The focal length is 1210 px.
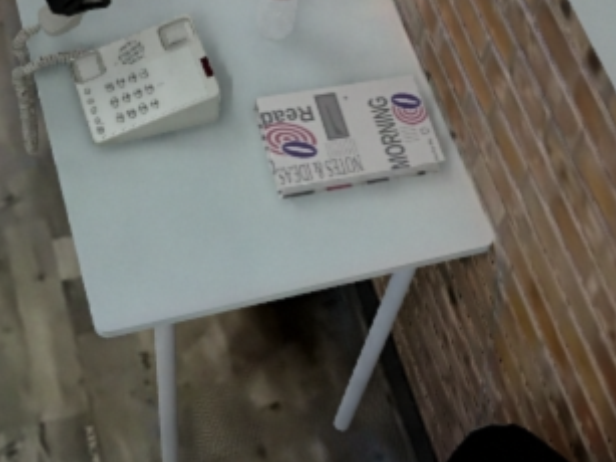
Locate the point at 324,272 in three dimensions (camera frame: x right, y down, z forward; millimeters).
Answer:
(24, 60, 1773)

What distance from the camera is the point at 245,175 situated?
6.044 ft

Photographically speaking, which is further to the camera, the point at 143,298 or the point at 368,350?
the point at 368,350

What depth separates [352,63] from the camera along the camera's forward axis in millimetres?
1974

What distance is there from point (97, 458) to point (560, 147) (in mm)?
1226

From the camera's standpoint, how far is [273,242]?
5.871ft

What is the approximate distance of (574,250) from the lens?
1.592 meters

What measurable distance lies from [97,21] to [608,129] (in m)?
0.900

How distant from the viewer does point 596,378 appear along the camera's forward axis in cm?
160.8

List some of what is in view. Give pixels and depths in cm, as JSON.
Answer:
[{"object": "white coiled phone cord", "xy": [31, 135], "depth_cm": 201.3}]

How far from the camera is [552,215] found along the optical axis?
5.395 ft

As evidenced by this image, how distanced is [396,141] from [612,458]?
57.6cm

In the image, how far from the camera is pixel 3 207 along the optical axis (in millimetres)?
2635

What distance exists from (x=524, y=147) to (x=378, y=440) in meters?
0.960

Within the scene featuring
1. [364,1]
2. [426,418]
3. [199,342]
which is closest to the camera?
[364,1]

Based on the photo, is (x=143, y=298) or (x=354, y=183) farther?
(x=354, y=183)

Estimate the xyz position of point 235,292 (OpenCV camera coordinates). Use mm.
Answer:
(-103, 87, 1741)

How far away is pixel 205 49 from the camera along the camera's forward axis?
1.955 m
